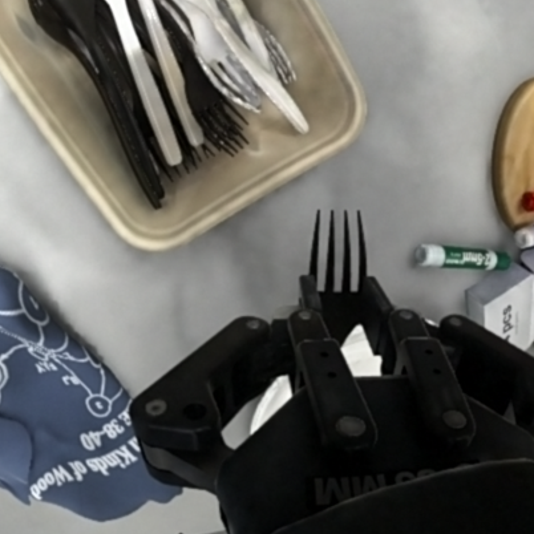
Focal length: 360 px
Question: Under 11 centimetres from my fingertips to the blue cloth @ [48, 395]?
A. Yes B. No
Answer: B

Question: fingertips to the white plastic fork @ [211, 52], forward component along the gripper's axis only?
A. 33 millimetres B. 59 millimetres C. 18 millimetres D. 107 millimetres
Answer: B

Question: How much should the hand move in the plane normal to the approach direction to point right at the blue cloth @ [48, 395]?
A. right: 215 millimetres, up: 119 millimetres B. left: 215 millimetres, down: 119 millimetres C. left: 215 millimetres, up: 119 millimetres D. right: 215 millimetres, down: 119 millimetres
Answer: B

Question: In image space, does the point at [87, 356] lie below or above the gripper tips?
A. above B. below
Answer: B

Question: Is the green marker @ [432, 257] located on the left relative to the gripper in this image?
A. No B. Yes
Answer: A

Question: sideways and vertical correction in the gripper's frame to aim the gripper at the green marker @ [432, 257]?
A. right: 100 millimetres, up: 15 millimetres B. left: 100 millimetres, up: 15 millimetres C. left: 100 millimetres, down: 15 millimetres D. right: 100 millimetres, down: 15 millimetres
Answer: D

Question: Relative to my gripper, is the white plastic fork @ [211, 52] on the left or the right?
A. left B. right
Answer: A

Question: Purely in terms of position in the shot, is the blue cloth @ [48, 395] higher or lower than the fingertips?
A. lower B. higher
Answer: A

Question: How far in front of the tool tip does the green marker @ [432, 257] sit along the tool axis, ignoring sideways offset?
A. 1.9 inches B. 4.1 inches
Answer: B

